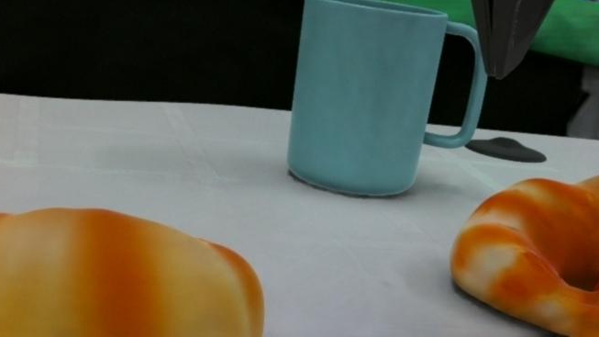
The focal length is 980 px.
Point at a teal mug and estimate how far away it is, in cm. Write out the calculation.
Position in the image: (359, 139)
Opposite edges: (294, 88), (480, 110)
Apparent size = sqrt((480 - 294)**2 + (110 - 88)**2) = 187 px
True size ~ 10.3 cm
Depth = focal length * true size / apparent size = 980 * 10.3 / 187 = 54.0 cm
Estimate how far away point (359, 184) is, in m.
0.508
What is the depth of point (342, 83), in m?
0.498
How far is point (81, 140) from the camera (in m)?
0.548
